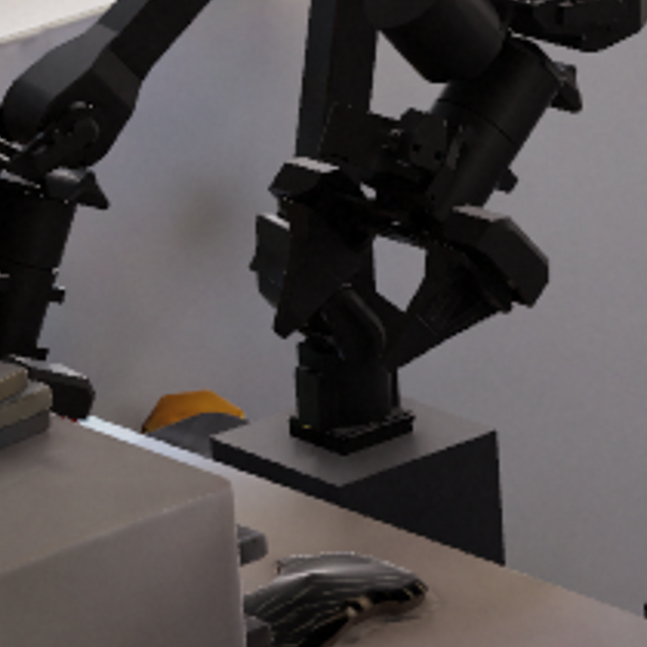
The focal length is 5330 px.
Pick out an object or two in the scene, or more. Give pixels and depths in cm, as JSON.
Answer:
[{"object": "black striped cloth", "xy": [312, 599], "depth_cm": 333.0}]

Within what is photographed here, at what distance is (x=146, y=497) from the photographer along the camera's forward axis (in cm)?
295.8

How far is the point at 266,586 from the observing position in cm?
336.5

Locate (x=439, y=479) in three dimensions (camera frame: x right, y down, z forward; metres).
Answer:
(0.078, 0.106, 3.621)

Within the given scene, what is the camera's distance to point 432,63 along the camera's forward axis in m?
3.01

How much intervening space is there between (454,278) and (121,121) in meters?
0.53

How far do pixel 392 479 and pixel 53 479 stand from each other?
0.63 m

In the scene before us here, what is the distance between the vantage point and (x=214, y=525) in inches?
116.56

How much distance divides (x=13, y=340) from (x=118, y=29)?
214 millimetres

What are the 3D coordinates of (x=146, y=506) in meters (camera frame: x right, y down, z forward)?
(-0.098, 0.101, 2.945)

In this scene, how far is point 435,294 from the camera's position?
2.98m

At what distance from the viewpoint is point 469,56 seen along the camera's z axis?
300.7 centimetres

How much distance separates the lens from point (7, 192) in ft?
11.37

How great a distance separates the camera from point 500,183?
119.94 inches
